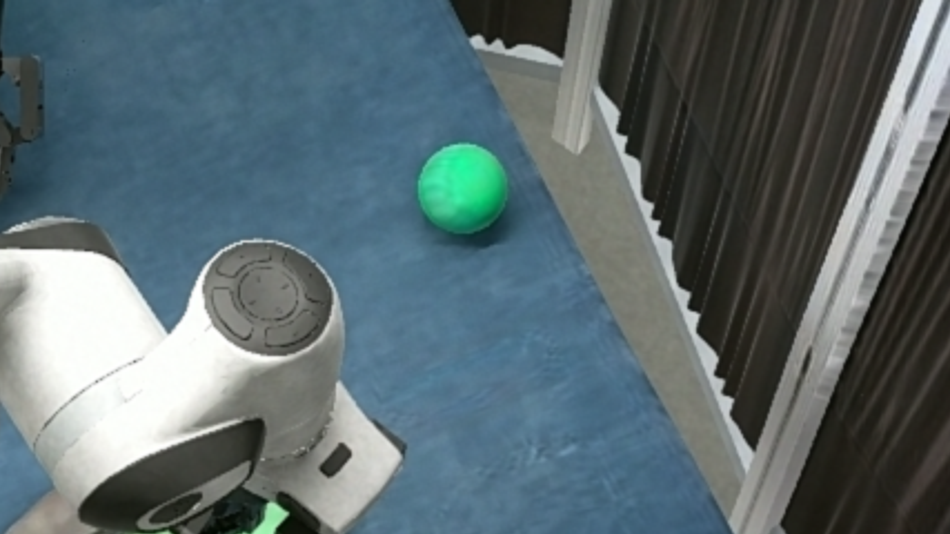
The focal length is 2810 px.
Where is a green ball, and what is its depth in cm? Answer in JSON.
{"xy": [452, 192], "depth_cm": 197.0}
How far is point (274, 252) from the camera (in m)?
1.482
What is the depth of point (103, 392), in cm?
147.8
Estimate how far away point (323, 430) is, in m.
1.588
